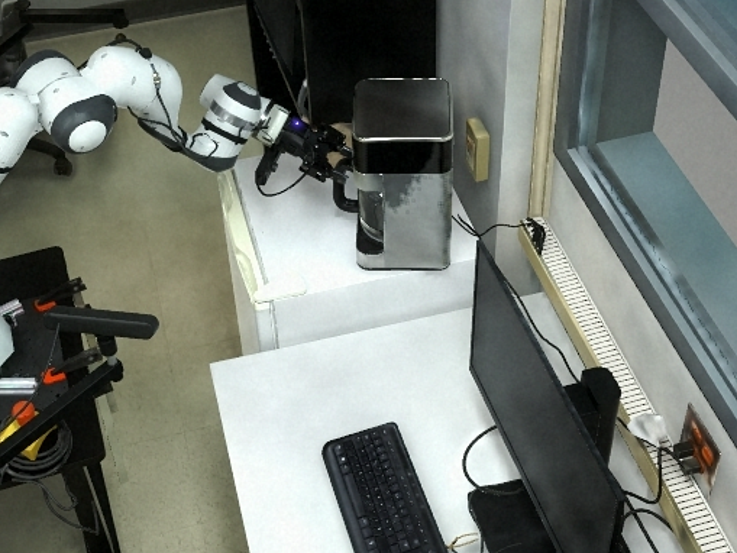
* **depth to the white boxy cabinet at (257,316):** 2.54 m.
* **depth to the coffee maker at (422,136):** 2.30 m.
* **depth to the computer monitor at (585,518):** 1.84 m.
